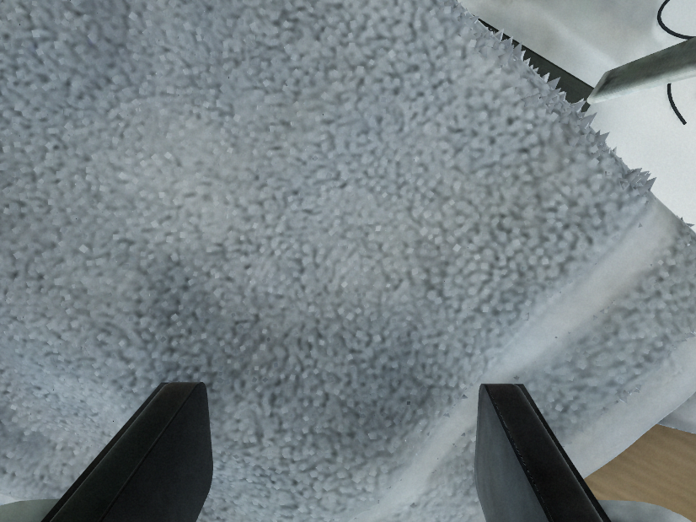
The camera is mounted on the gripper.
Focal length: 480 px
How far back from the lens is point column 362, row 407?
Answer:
10.7 centimetres
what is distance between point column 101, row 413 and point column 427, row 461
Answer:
8.1 centimetres
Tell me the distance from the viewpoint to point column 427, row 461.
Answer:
11.0 centimetres
